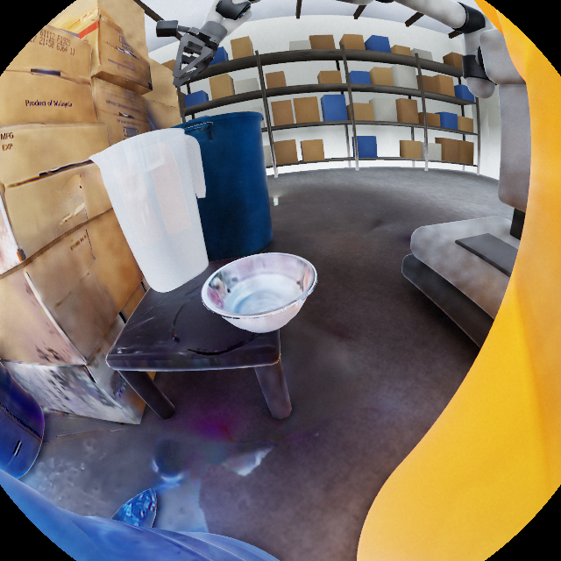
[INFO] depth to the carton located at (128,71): 0.364m
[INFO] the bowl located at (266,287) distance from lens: 0.362m
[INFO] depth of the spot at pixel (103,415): 0.345m
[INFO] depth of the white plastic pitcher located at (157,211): 0.336m
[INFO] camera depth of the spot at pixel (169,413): 0.375m
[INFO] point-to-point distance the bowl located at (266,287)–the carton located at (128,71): 0.678m
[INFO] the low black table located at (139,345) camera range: 0.299m
